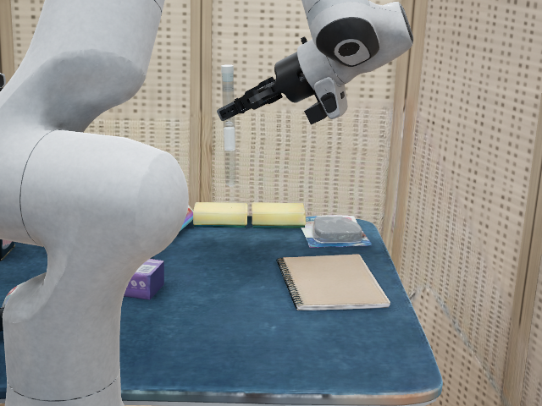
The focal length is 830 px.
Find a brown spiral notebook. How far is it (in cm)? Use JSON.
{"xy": [340, 274], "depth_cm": 144.9}
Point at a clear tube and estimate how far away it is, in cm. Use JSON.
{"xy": [230, 140], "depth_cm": 142.7}
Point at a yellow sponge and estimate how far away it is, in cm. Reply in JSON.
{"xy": [278, 217], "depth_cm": 168.2}
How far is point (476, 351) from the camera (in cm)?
182.8
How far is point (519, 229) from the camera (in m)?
1.658
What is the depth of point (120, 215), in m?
0.702
